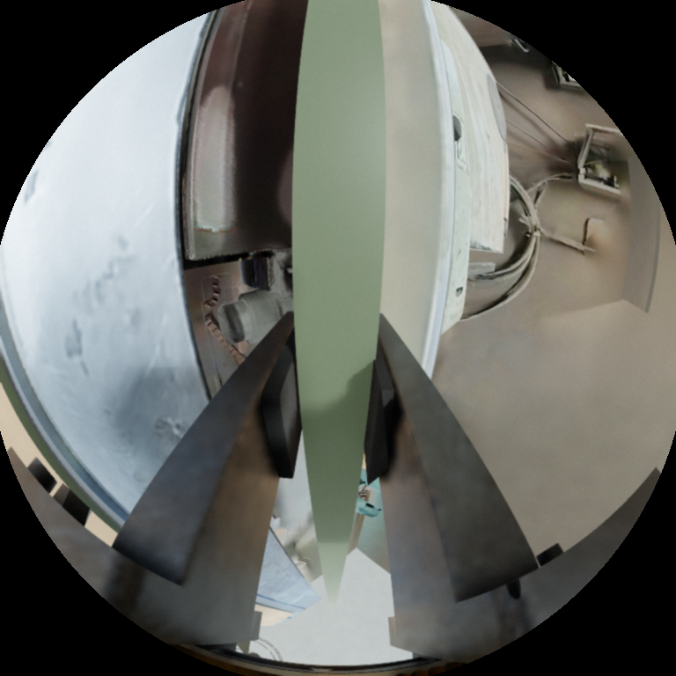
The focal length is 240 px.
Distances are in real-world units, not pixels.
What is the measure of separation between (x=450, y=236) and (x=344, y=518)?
0.194 meters

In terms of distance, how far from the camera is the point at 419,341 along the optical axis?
0.209 m

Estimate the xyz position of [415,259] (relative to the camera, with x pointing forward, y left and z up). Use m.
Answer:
(0.188, -0.065, 0.066)

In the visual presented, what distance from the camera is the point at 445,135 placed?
0.127m

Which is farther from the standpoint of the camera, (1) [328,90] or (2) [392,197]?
(2) [392,197]

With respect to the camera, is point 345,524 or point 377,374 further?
point 345,524

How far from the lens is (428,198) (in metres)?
0.161

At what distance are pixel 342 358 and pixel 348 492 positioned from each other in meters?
0.048

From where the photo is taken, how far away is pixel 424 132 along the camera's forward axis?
0.137m

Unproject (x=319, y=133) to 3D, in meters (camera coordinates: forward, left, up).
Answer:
(0.029, 0.003, 0.033)

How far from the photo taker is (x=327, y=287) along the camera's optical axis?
0.131ft

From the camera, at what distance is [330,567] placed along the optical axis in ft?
0.357

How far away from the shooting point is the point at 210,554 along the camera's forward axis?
0.046ft

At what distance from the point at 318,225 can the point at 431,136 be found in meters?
0.190

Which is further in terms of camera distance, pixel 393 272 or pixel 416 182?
pixel 393 272

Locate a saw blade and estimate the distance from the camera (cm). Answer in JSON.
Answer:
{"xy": [499, 122], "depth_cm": 48.6}

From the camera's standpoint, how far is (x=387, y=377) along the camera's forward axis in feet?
0.129

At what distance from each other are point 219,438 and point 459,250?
0.366 m
